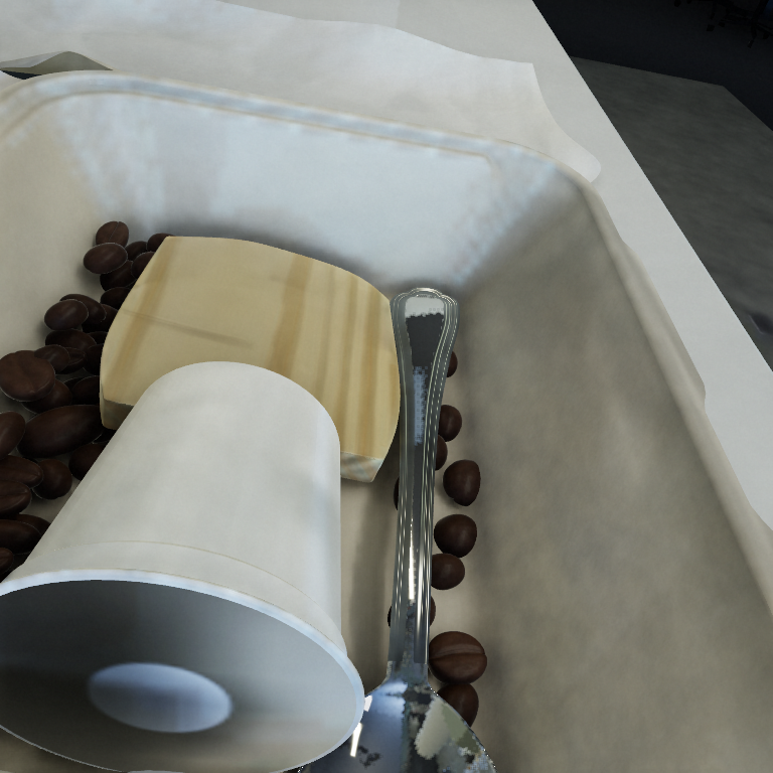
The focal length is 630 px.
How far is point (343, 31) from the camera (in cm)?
34.6
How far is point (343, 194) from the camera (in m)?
0.184
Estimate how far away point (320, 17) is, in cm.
39.8
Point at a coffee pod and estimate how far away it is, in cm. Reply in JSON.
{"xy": [146, 574], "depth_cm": 6.3}
